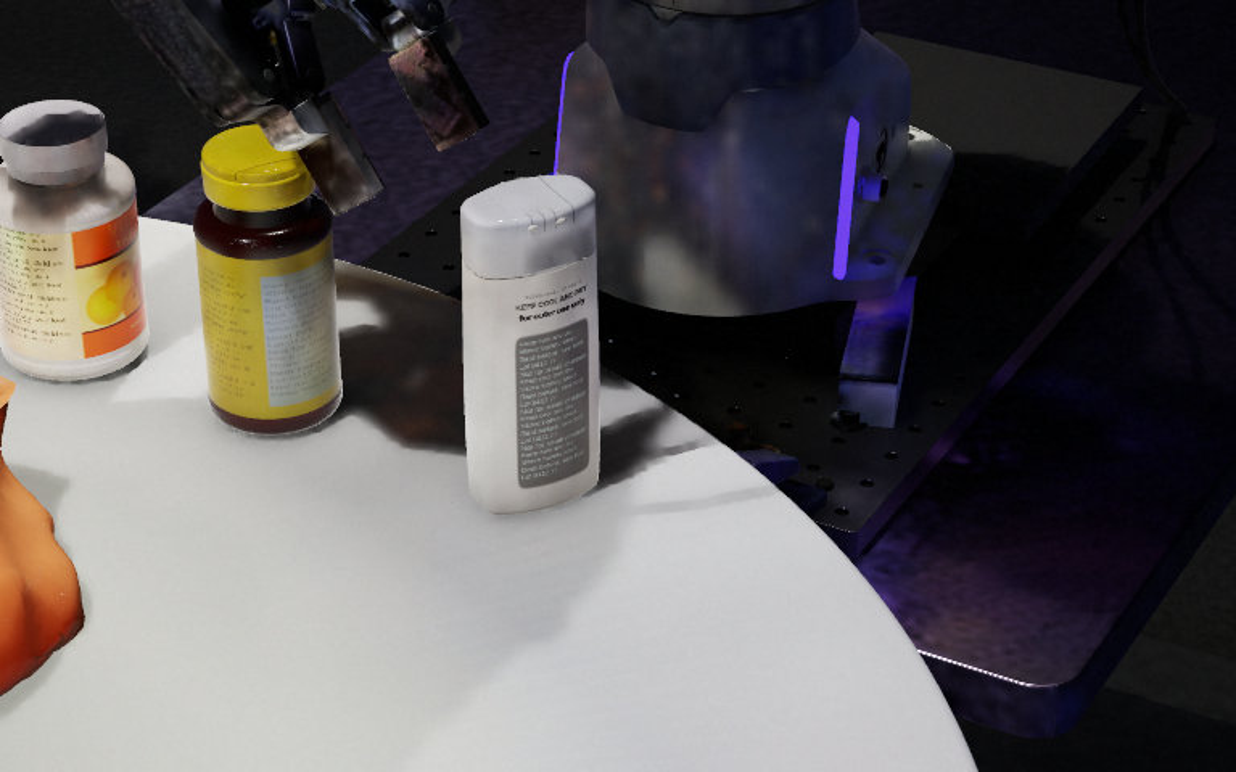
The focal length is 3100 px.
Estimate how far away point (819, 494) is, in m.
1.304
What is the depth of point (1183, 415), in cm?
140.2
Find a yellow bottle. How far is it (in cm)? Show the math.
Pixel: (264, 299)
Opposite edges: (201, 318), (336, 310)
Size in the image = √((336 - 201)² + (318 - 310)²) = 135 px
Actual size ≈ 4.9 cm
Depth = focal length · actual size / size in the image = 3100 · 4.9 / 135 = 112.5 cm
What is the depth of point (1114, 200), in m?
1.559
